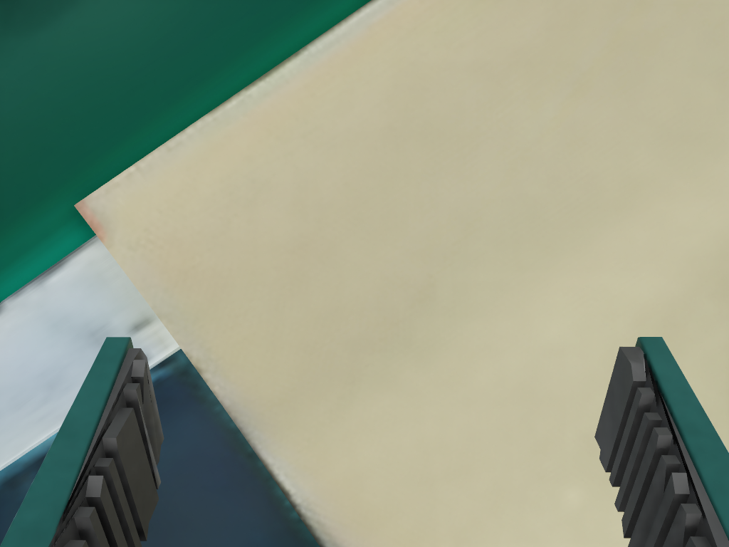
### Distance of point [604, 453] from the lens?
130 mm

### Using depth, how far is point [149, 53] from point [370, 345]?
131 mm

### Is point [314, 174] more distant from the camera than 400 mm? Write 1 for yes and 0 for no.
0

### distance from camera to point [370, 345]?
259 mm

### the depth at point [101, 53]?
263 mm

